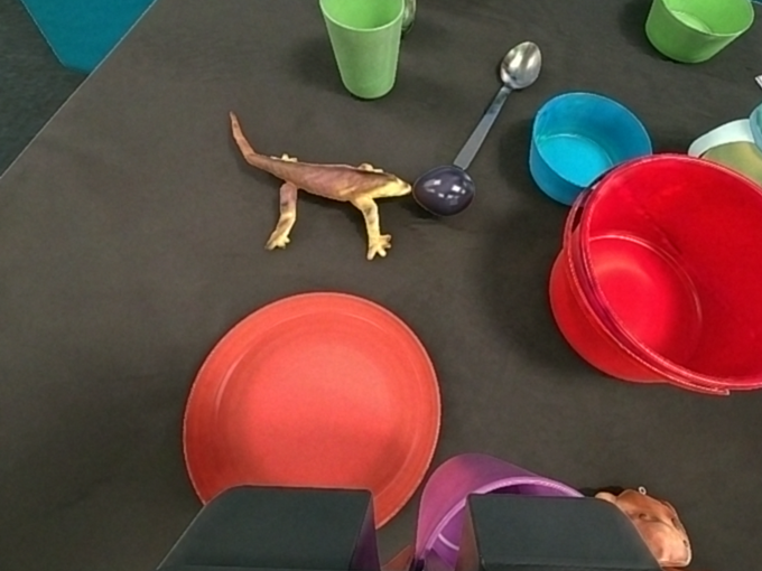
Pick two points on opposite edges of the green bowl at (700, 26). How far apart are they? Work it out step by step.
Actual size ≈ 10.5 cm
Edge pixels: (653, 1), (741, 33)
Size in pixels = √((741 - 653)² + (33 - 1)²) = 94 px
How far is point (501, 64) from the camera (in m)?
0.43
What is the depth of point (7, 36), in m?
1.07
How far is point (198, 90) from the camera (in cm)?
38.0
